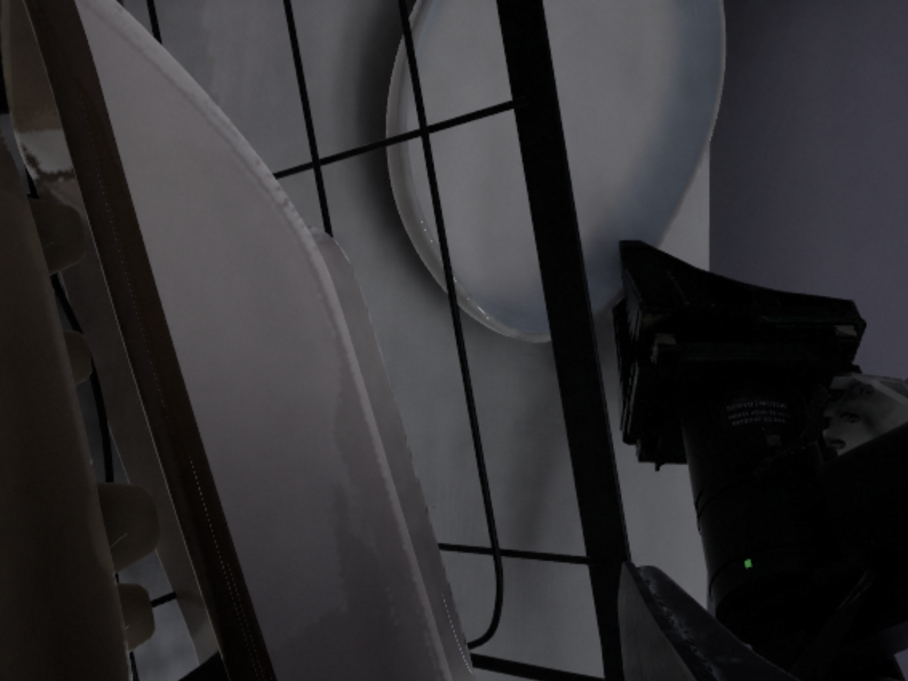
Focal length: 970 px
the point at [224, 45] distance (gripper tips) (centimetres): 30
claw tip to the black wire dish rack at [548, 188] distance (centimetres): 15
fingertip approach offset of the point at [763, 582] (centimetres): 12
